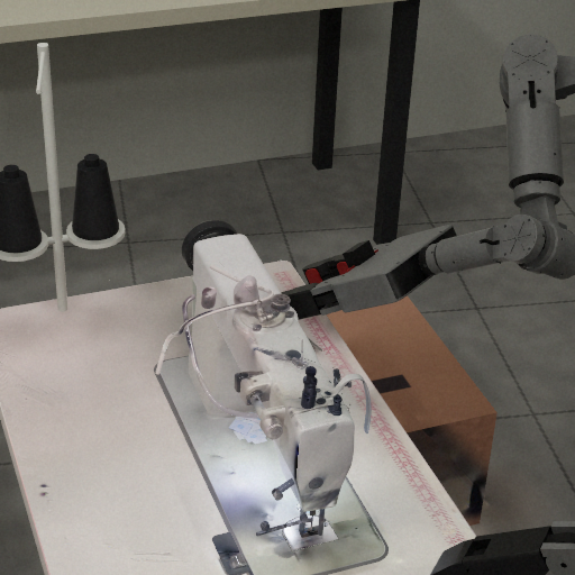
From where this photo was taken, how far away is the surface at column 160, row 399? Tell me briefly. 183 cm or so.
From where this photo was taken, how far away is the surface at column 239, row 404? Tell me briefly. 179 cm or so.
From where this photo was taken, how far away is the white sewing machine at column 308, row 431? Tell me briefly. 146 cm or so.
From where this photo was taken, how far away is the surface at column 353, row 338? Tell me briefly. 274 cm or so.
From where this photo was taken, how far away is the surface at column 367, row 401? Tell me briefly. 153 cm or so.
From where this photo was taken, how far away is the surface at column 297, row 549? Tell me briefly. 159 cm or so.
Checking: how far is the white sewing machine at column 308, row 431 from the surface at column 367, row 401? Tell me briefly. They're about 10 cm apart.
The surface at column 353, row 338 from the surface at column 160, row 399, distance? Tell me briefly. Just about 97 cm.
